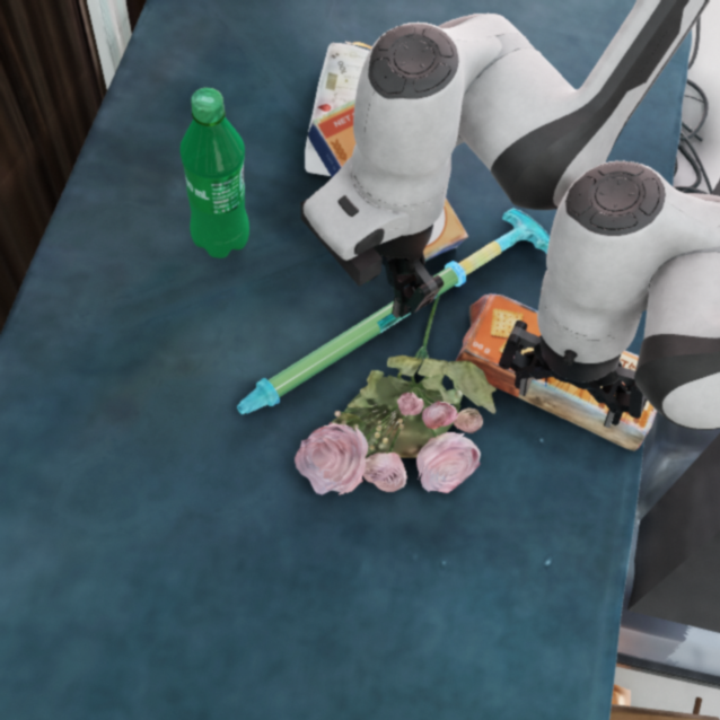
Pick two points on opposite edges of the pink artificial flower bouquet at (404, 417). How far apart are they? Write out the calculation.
Physical size ≈ 14.8 cm
Edge pixels: (368, 384), (467, 477)
Apparent size = √((467 - 368)² + (477 - 384)²) = 136 px
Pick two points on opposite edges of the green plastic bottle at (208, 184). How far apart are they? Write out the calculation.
Physical size ≈ 6.0 cm
Edge pixels: (186, 186), (243, 183)
Apparent size = √((243 - 186)² + (186 - 183)²) = 57 px
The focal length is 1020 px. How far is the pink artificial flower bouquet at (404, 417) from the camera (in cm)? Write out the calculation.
Distance from the camera = focal length × physical size / apparent size = 1020 × 14.8 / 136 = 111.0 cm
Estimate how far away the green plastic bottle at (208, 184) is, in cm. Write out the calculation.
Distance from the camera = focal length × physical size / apparent size = 1020 × 6.0 / 57 = 107.4 cm
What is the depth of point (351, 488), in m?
1.035
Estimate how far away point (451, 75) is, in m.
0.779
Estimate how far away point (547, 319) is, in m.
0.858
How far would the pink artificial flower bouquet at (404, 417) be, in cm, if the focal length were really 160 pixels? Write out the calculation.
Distance from the camera = focal length × physical size / apparent size = 160 × 14.8 / 136 = 17.4 cm
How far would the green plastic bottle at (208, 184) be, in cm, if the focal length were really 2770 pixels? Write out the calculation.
Distance from the camera = focal length × physical size / apparent size = 2770 × 6.0 / 57 = 291.6 cm
